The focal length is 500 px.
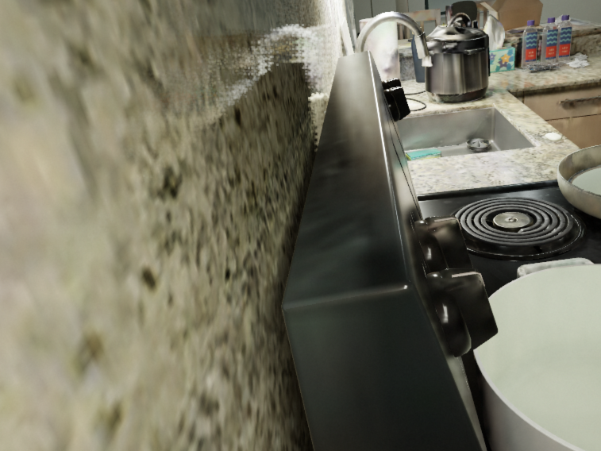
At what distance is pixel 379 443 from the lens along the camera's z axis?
24.2 centimetres

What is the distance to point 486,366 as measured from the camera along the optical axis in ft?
1.458

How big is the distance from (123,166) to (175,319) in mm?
60

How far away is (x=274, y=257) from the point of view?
0.362 metres

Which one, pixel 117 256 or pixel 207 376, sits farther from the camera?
pixel 207 376

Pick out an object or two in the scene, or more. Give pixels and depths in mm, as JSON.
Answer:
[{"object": "range knob", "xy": [477, 324], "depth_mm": 273}, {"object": "pan", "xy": [586, 158], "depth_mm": 903}, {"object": "pressure cooker", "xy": [448, 48], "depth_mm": 1764}]

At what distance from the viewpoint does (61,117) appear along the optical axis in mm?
138

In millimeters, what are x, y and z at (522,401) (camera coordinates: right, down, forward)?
(217, 172, 459)

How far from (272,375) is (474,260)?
1.656ft

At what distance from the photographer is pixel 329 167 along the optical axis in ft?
1.178

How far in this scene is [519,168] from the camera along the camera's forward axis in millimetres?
1187

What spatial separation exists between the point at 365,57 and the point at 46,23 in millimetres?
721

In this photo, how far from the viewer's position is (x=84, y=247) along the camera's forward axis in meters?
0.140

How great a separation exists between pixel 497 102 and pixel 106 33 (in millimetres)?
1832

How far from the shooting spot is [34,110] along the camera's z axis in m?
0.128

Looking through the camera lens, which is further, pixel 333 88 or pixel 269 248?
pixel 333 88

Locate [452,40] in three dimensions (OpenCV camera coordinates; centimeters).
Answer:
(53.8, -65.3, 175.5)

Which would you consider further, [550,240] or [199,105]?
[550,240]
